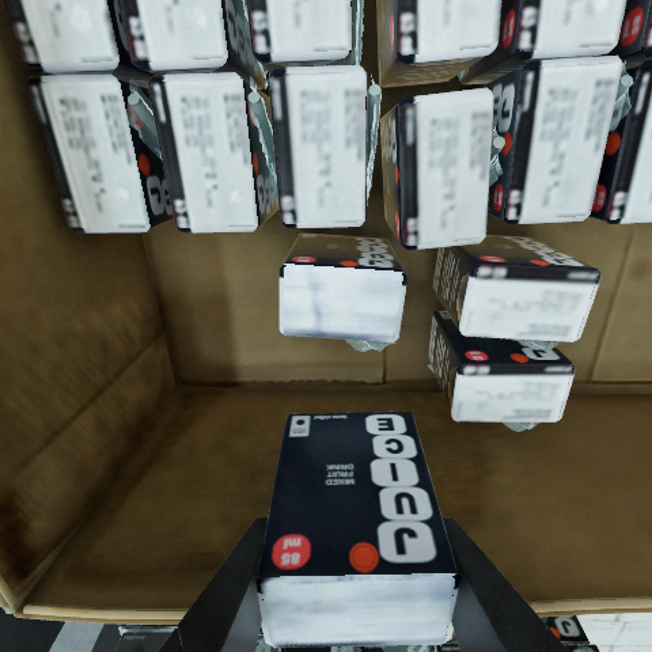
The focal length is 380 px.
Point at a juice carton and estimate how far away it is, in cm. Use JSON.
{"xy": [361, 500], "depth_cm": 10.7}
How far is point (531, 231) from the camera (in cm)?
19.9
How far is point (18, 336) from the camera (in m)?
0.123
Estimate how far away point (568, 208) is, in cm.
13.5
